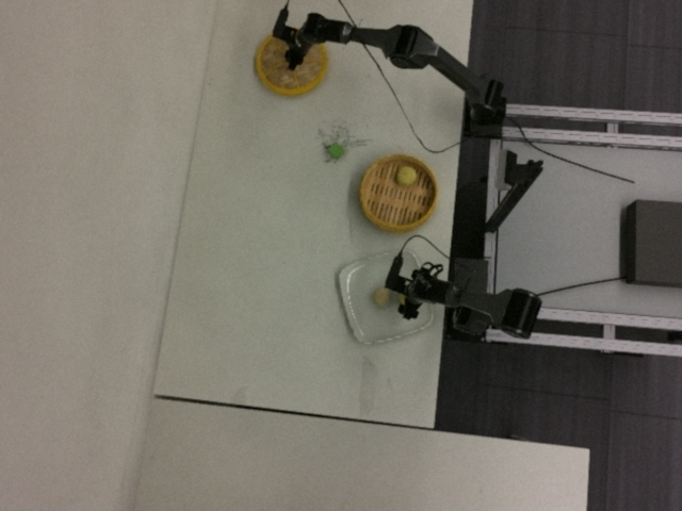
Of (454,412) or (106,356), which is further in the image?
(454,412)

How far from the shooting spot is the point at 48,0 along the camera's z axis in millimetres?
1119

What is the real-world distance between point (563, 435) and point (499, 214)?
1.181 m

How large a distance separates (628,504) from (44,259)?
219.4cm

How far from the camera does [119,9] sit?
4.545 feet

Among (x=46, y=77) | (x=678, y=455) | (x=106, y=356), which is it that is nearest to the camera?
(x=46, y=77)

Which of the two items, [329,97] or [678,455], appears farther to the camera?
[678,455]

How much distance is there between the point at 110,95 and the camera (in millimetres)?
1384

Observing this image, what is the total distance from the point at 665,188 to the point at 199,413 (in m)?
1.476

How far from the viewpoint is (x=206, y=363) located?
183.3 cm

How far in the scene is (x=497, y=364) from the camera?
2.510m

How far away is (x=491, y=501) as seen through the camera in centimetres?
172.1

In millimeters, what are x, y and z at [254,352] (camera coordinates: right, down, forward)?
(-244, 274, 1830)

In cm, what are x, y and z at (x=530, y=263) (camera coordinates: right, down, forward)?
(54.3, 2.3, 186.4)

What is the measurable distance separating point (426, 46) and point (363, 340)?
2.590 ft

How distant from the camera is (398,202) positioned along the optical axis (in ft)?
6.084

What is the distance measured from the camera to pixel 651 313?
1817 millimetres

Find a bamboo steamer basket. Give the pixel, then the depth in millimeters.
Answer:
[405, 162], 1874 millimeters
